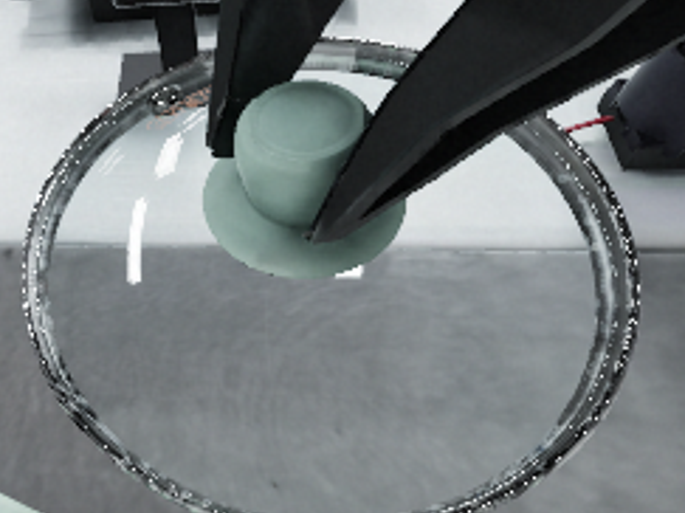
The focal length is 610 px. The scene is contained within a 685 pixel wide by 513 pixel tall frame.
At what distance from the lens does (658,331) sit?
15.65 inches

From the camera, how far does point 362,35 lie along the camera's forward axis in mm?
495

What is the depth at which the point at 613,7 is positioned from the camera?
0.300 ft

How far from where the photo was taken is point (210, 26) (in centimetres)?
48.5

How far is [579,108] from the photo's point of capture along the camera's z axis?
0.476 m

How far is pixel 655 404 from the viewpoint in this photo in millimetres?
373

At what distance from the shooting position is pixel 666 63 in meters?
0.407

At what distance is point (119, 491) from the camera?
11.55 inches

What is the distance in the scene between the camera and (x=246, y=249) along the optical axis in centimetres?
14.6
